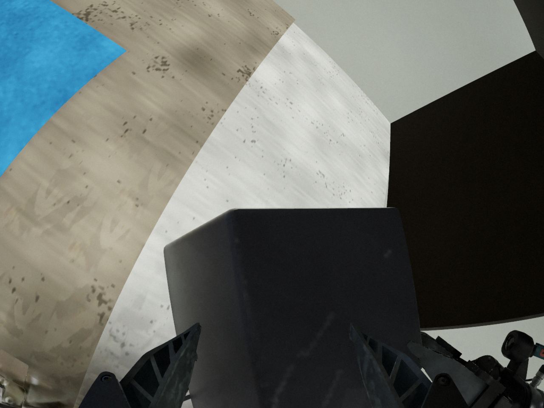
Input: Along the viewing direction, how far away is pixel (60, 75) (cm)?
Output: 20.1 cm
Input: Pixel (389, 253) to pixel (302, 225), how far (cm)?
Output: 10.3 cm
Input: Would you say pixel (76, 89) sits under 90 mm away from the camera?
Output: no
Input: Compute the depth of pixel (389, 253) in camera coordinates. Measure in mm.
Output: 224 mm
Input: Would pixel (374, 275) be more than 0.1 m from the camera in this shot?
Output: yes
